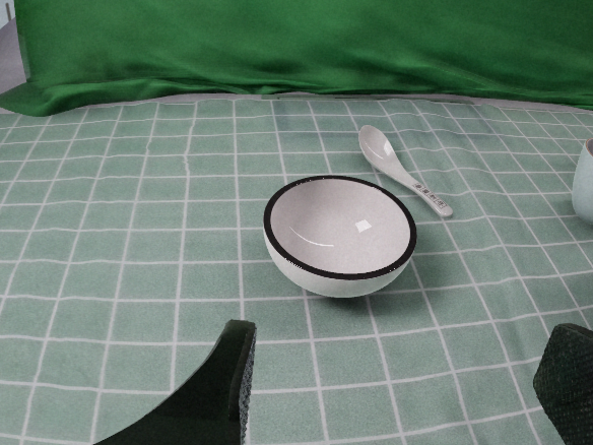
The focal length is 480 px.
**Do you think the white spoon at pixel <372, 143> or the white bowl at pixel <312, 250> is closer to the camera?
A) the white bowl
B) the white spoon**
A

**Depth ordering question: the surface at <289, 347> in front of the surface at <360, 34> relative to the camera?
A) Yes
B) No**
A

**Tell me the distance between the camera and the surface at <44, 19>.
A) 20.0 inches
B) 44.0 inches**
A

